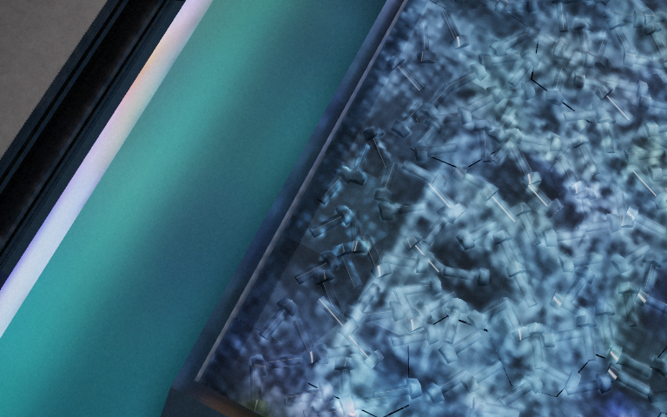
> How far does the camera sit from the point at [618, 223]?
363 millimetres or so.
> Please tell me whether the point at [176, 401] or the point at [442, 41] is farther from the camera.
The point at [442, 41] is more distant.
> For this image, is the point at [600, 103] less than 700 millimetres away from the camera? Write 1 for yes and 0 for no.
1
